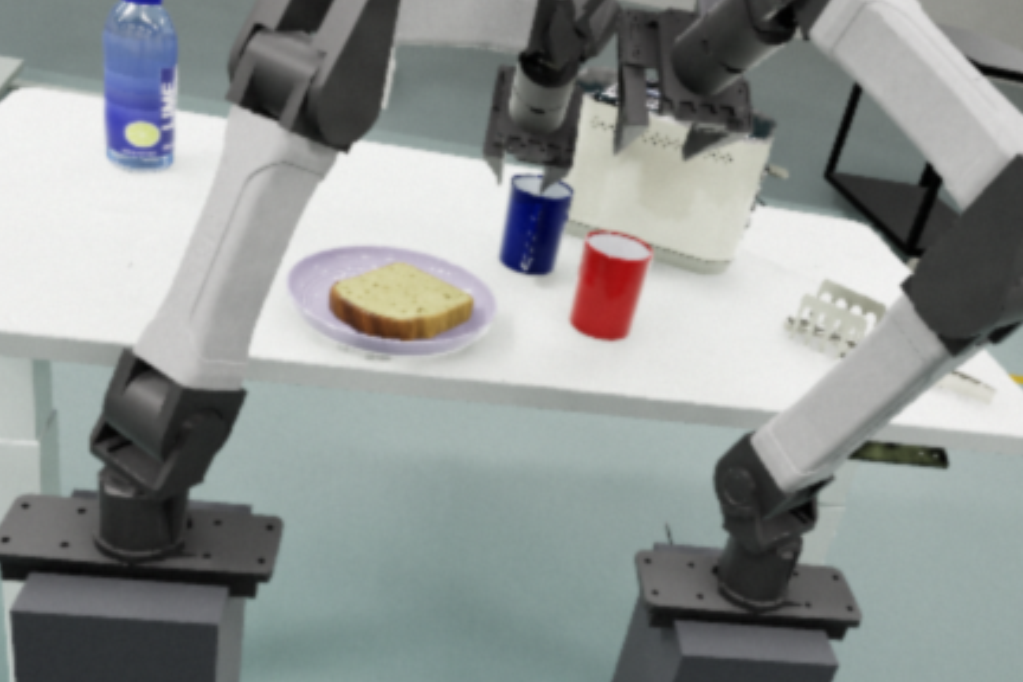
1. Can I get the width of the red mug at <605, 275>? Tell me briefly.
Maybe 6.9 centimeters.
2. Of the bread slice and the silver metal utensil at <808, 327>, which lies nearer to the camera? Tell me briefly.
Closer: the bread slice
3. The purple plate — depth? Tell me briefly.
Depth: 95.4 centimeters.
